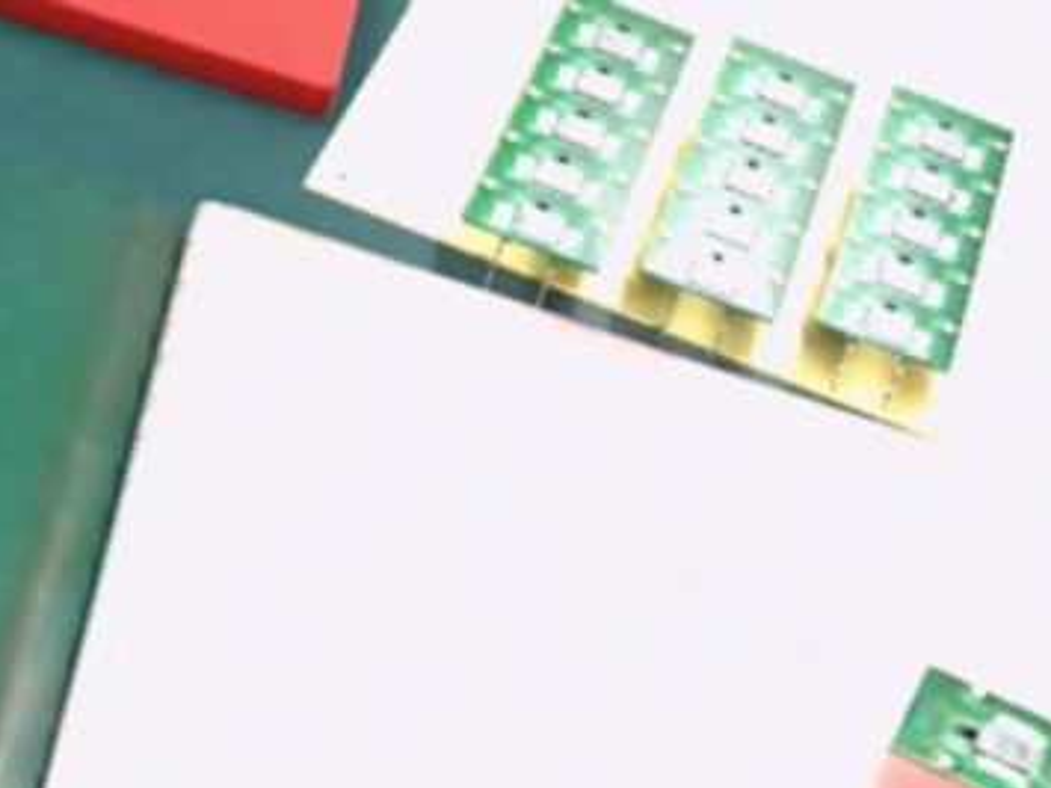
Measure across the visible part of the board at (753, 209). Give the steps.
Physical size ≈ 4.1 cm
Opposite edges: (675, 178), (806, 230)
Size in the image = √((806 - 675)² + (230 - 178)²) = 141 px
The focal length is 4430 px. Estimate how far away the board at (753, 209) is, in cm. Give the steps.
Distance = focal length · physical size / size in the image = 4430 · 4.1 / 141 = 128.8 cm
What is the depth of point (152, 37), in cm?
128.9
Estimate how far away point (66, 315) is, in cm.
118.3
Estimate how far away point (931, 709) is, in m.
1.11
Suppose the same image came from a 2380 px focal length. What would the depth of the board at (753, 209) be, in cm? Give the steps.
Distance = focal length · physical size / size in the image = 2380 · 4.1 / 141 = 69.2 cm
